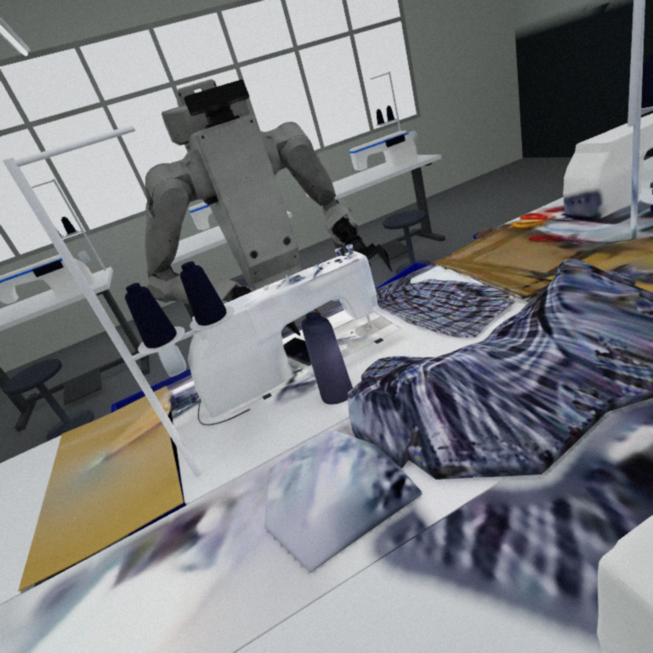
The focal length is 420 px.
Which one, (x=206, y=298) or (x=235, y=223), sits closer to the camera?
(x=206, y=298)

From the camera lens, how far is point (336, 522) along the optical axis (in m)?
0.727

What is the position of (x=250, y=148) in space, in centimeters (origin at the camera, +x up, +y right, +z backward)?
(53.2, -22.7, -125.6)

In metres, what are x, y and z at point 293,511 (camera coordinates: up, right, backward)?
(-0.340, -0.060, -0.774)

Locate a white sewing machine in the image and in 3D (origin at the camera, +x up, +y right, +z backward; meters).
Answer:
[218, 366], at (-0.103, -0.279, -1.092)

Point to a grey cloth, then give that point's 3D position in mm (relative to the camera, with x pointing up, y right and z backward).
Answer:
[333,502], at (-317, 13, -756)

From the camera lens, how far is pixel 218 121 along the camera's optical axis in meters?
1.209

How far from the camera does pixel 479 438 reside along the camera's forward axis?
76.1cm

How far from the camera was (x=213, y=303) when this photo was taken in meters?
0.812

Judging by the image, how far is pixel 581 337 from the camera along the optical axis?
0.873m

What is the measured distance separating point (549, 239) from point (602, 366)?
0.738m

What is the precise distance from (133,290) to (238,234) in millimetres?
616

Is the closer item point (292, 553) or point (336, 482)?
point (292, 553)

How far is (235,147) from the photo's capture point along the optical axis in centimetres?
124.0

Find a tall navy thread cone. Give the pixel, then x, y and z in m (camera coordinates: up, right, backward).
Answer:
(330,388), at (-0.152, 0.009, -1.022)

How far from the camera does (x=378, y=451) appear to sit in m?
0.827

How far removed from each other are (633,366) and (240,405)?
90.7 cm

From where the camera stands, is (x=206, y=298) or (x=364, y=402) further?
(x=364, y=402)

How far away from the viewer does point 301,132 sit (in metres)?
1.391

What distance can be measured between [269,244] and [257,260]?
0.066 meters
